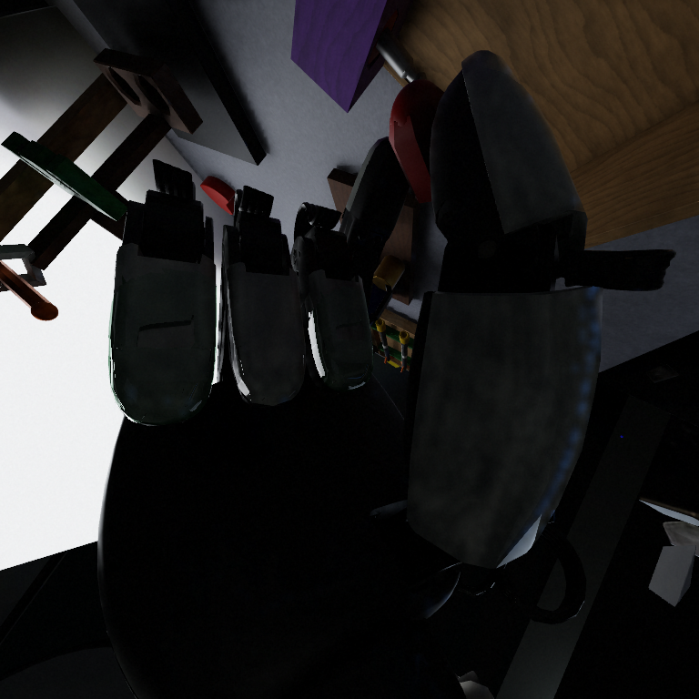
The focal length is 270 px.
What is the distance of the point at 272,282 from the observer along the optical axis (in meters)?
0.064

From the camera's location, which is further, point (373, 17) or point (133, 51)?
point (133, 51)

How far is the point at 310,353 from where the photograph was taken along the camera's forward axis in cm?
7.4

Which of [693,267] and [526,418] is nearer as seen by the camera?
[526,418]

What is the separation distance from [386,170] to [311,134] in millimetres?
186

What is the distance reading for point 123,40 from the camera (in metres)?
0.228

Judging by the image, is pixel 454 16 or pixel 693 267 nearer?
pixel 454 16

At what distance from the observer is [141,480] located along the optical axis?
0.061 metres

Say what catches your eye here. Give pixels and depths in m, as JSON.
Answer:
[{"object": "wooden rack", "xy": [143, 90], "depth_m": 0.217}, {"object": "red heart block", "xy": [218, 188], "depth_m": 0.396}, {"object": "yellow cylinder", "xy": [395, 268], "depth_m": 0.292}]

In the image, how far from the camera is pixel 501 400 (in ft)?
0.141

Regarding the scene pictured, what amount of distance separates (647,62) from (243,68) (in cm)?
24.3

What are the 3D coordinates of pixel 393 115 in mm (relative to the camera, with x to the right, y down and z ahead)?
(12, -65, 76)

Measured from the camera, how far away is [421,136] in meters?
0.075

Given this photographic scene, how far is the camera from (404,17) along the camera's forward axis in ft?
0.397

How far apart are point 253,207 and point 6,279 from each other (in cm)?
25.1

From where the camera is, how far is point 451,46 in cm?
12.3

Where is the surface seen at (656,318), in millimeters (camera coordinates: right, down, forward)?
(222, -23, 198)

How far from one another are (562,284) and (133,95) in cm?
39.6
